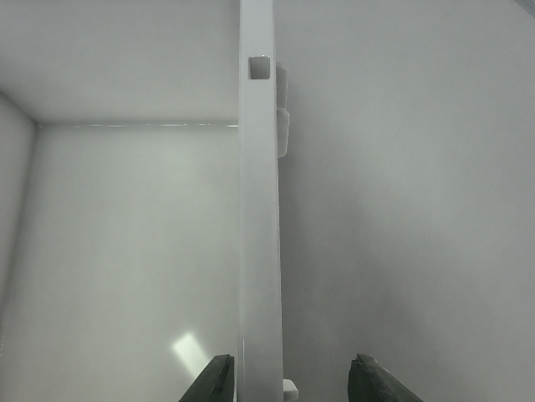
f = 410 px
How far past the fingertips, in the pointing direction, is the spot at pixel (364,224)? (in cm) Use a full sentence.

The forward distance from the fingertips along the approach axis to the spot at pixel (364,224) is 7.1 cm.

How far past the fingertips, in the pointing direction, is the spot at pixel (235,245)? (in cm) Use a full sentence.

The forward distance from the fingertips along the approach axis to the spot at pixel (235,245) is 6.1 cm.

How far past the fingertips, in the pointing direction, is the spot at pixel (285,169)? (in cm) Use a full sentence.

The forward distance from the fingertips along the approach axis to the spot at pixel (285,169) is 9.2 cm.

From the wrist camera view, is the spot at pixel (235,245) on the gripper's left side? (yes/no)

Yes.

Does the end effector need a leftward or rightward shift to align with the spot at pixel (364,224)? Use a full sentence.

Relative to my fingers, the spot at pixel (364,224) is on my right.

